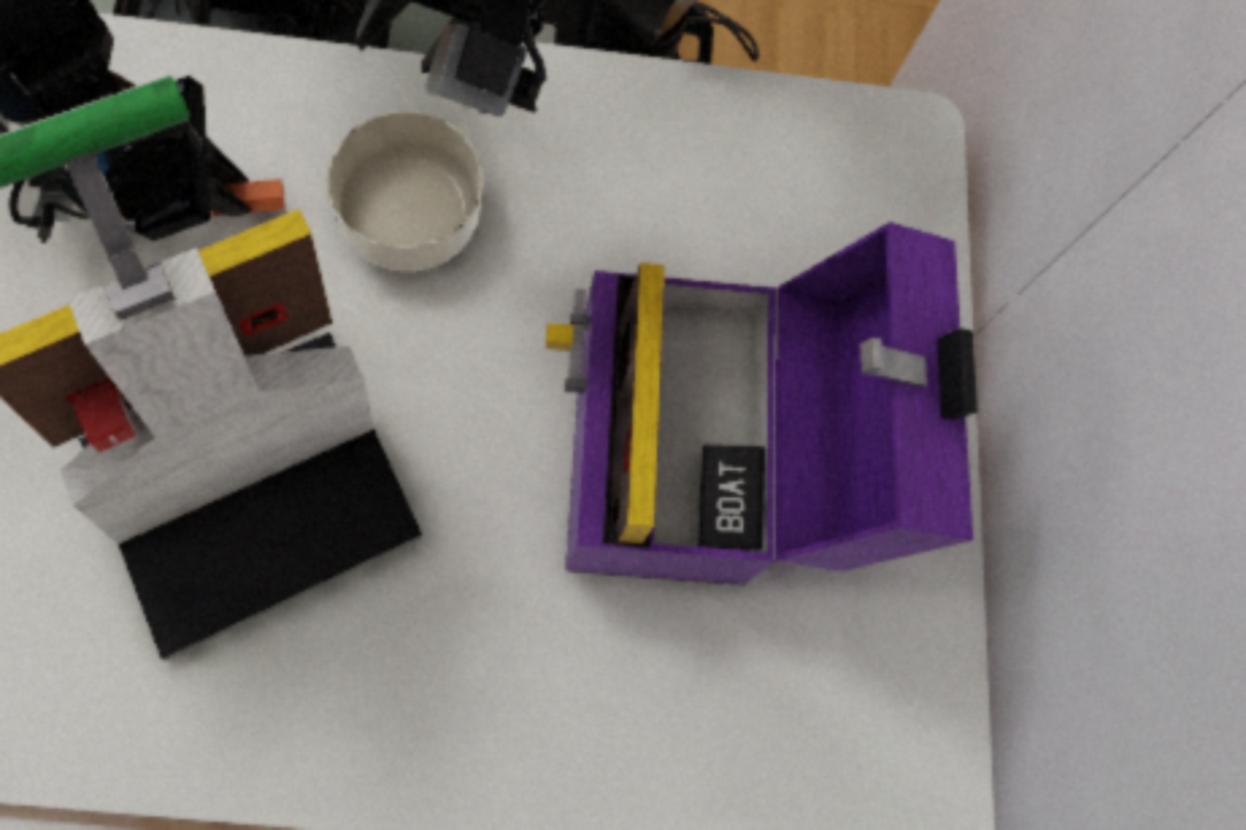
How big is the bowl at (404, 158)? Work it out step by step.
Real span ≈ 12.0 cm
Edge pixels: (405, 110), (405, 270)
Span in the image = 270 − 110 = 160 px
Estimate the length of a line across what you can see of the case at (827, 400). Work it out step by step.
Real span ≈ 25.2 cm
Edge pixels: (576, 433), (975, 382)
Span in the image = √((975 − 576)² + (433 − 382)²) = 402 px
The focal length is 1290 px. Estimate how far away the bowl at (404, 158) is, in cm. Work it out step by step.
Distance = focal length × real span ÷ span in the image = 1290 × 12.0 ÷ 160 = 96.8 cm
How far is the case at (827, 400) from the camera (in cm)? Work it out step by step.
Distance = focal length × real span ÷ span in the image = 1290 × 25.2 ÷ 402 = 80.9 cm
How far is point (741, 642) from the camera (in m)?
0.88
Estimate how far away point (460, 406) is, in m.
0.93
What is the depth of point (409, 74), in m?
1.03
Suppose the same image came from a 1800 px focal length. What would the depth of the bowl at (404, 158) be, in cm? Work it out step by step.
Distance = focal length × real span ÷ span in the image = 1800 × 12.0 ÷ 160 = 135.0 cm
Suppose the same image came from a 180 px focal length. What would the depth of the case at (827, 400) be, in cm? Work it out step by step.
Distance = focal length × real span ÷ span in the image = 180 × 25.2 ÷ 402 = 11.3 cm
